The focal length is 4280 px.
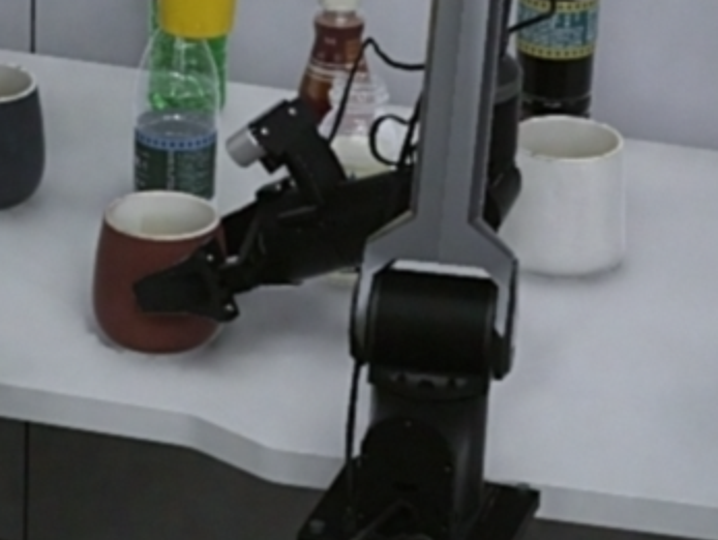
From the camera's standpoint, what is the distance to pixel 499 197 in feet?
9.02

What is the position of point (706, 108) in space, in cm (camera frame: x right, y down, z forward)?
(26.3, -12.2, 323.1)

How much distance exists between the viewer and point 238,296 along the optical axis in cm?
296.4

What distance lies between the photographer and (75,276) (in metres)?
2.98

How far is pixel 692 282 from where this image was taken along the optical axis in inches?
118.83

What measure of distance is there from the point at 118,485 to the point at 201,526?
76 mm

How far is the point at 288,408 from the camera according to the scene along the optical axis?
2.81m

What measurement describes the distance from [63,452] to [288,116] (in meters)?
0.75

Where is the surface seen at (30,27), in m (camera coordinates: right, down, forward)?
(-0.258, -0.190, 3.359)

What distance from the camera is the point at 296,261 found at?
2814mm

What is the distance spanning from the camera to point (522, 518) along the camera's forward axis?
8.557ft

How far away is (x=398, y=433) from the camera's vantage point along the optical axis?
100.00 inches

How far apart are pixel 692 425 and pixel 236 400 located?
0.30 meters

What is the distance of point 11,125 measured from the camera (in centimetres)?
304.6

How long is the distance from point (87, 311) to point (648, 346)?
1.260 ft

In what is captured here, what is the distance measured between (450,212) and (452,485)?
162 millimetres

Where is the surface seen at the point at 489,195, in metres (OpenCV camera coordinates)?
(0.083, -0.048, 2.736)
